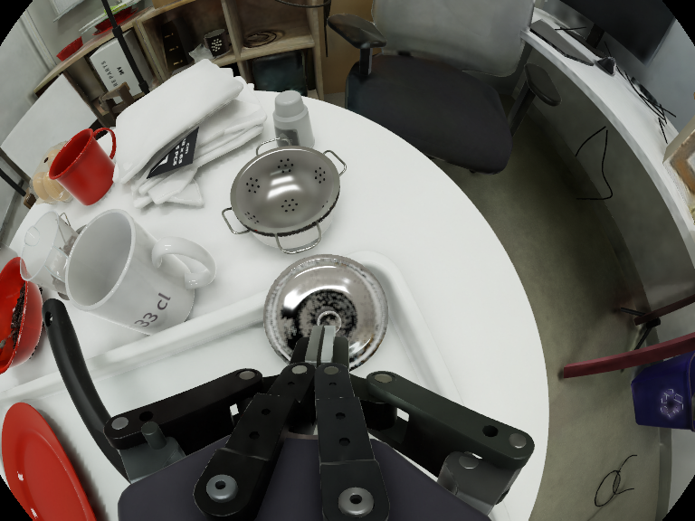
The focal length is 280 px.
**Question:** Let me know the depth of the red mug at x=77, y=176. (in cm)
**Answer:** The red mug at x=77, y=176 sits about 23.5 centimeters away.

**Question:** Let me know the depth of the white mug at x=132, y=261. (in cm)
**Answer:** The white mug at x=132, y=261 sits about 14.9 centimeters away.

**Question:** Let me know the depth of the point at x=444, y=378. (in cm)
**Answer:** The point at x=444, y=378 sits about 18.5 centimeters away.

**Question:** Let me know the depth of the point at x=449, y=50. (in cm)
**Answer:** The point at x=449, y=50 sits about 77.0 centimeters away.

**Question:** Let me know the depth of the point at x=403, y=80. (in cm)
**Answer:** The point at x=403, y=80 sits about 74.0 centimeters away.

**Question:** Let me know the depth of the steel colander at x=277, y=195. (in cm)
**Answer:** The steel colander at x=277, y=195 sits about 27.2 centimeters away.

